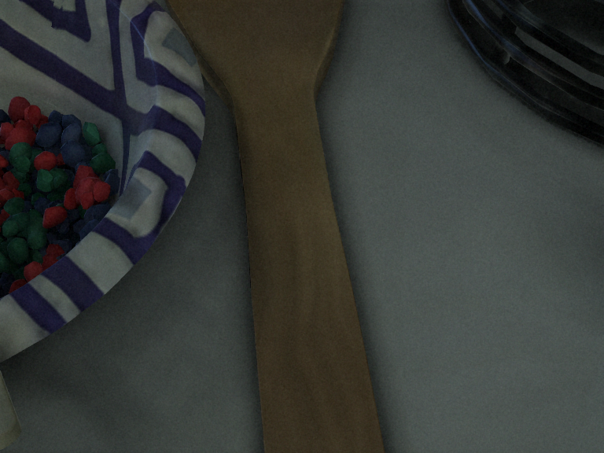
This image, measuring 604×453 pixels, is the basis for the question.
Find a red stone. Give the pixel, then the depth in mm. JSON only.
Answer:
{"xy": [21, 104], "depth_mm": 263}

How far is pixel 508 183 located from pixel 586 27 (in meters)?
0.071

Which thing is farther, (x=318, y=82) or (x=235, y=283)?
(x=318, y=82)

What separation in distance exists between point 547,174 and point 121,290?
0.112m

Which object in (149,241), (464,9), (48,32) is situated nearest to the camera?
(149,241)

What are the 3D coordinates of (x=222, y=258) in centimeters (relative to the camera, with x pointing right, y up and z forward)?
(-1.9, -0.8, 24.0)

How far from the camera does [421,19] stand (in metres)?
0.301

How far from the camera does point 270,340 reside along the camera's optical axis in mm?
217

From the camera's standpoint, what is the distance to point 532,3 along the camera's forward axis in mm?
305

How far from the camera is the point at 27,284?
189 mm

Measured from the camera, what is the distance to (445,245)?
242mm

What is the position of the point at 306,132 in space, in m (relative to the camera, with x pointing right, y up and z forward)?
(0.001, 0.024, 0.257)

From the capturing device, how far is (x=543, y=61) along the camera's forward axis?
262 millimetres

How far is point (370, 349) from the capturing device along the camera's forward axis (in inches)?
8.76

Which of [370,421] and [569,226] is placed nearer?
[370,421]

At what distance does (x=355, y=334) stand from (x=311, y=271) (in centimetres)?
2.0

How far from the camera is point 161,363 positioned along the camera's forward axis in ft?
0.725

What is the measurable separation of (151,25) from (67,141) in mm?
37
